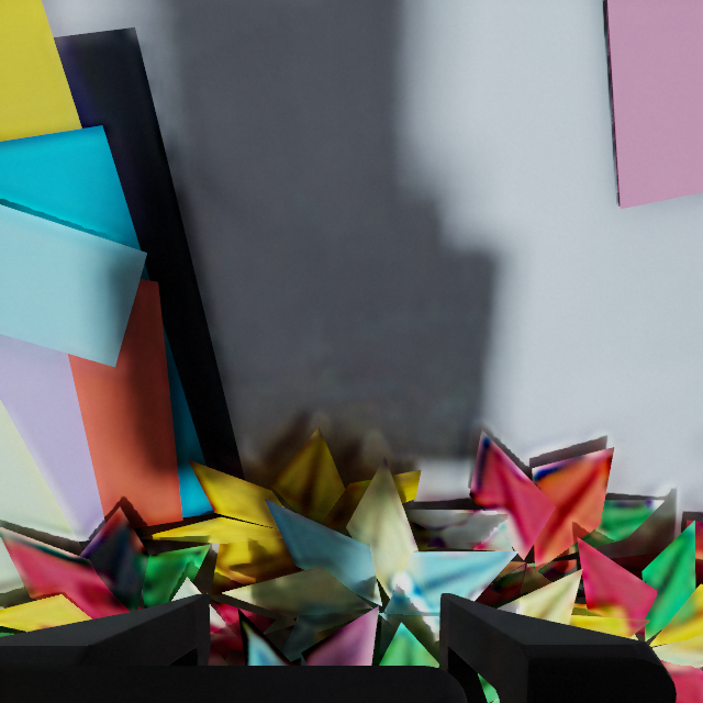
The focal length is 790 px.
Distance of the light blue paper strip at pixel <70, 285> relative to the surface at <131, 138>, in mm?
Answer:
43
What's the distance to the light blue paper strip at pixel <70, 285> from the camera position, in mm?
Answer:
214
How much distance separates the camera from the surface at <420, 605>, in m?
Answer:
0.250
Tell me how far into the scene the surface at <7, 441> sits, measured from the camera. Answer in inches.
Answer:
9.6
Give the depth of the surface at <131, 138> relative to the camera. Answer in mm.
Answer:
202
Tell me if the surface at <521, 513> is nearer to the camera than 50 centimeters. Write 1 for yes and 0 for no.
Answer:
1
